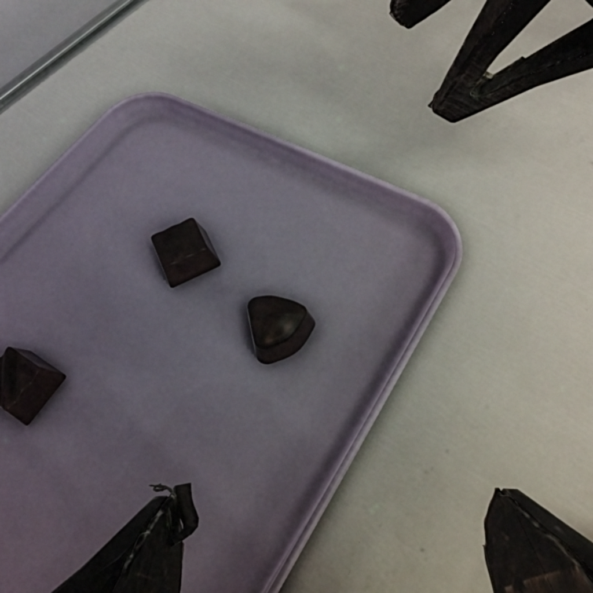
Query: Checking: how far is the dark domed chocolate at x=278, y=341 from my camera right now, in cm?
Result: Close to 20.6 centimeters.
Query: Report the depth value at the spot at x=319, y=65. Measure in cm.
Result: 30.4 centimeters, roughly.
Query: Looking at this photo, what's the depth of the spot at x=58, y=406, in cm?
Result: Around 22.1 centimeters.
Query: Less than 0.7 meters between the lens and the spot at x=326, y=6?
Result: yep
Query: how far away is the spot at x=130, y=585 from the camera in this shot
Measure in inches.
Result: Roughly 2.5 inches from the viewpoint.
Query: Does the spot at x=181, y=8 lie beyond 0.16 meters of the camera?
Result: yep
